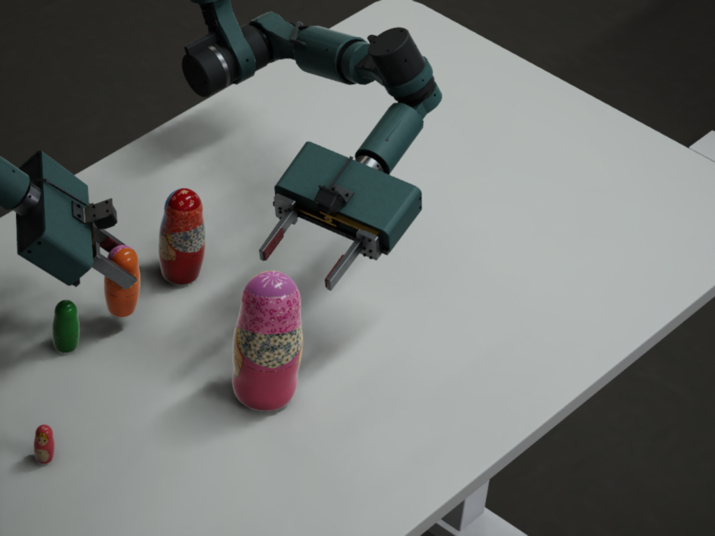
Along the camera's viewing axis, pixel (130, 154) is 3.0 metres out.
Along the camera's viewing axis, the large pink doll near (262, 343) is 2.5 metres out.
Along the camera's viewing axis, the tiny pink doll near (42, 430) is 2.5 metres out.
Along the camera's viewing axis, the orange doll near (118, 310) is 2.7 metres out.
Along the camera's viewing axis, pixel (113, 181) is 2.9 metres out.
